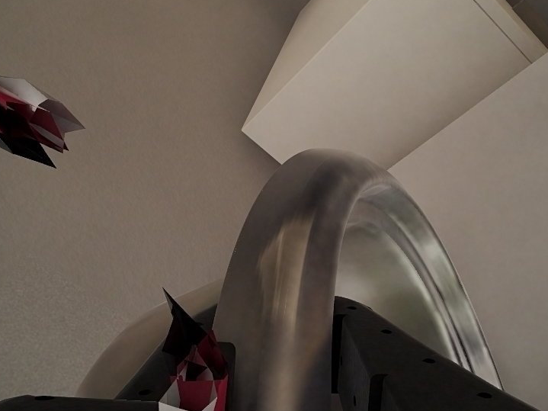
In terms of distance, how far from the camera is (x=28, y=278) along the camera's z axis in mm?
499

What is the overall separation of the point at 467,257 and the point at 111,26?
733 mm

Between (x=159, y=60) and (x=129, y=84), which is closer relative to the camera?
(x=129, y=84)

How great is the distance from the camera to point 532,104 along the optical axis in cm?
43.5

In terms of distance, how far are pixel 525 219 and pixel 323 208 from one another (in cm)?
30.5

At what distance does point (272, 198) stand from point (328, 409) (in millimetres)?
43

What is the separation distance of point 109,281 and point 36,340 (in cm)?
10.9

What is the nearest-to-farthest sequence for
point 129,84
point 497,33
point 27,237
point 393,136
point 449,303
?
point 449,303, point 27,237, point 497,33, point 129,84, point 393,136

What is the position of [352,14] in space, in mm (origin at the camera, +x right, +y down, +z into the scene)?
(123, -301, 754)

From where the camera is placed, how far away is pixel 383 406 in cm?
6.4

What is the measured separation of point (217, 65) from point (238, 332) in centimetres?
100.3

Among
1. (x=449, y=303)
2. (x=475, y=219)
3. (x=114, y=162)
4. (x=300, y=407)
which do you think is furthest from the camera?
(x=114, y=162)

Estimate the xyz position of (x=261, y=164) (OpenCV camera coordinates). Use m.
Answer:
(-0.024, -0.079, 0.921)

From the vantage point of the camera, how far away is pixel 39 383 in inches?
17.78

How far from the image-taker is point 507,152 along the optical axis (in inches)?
16.49

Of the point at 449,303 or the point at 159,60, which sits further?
the point at 159,60

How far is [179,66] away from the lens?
91.6 cm

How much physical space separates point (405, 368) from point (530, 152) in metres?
0.39

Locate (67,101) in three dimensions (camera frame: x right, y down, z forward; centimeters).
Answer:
(-29.4, -14.8, 67.1)

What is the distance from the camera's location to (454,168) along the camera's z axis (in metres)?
0.47

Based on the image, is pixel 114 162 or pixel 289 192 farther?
pixel 114 162

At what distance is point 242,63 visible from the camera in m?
1.10

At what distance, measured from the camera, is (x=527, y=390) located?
0.27 meters
